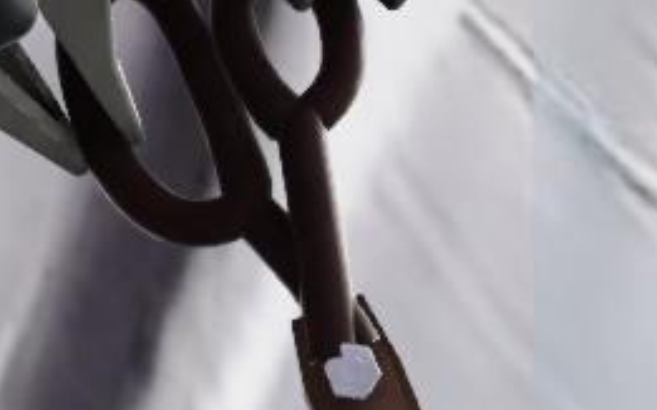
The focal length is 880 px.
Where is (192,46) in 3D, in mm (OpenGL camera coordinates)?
(-36, 42, -226)

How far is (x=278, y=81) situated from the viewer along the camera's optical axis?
22.4 centimetres

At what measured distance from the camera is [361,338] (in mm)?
207

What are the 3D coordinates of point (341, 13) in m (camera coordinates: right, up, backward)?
(0.003, 0.050, -0.226)

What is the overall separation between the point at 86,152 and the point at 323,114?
0.061 meters

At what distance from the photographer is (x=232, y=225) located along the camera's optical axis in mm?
215

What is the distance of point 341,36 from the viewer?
224mm

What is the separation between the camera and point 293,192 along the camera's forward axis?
0.705 ft

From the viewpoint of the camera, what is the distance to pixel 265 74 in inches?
8.80

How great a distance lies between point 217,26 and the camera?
0.229 m

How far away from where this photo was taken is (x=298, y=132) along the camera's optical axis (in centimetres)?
21.7

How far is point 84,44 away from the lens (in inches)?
7.29

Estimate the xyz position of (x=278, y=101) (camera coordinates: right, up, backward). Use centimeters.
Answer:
(-1.3, 2.6, -22.1)
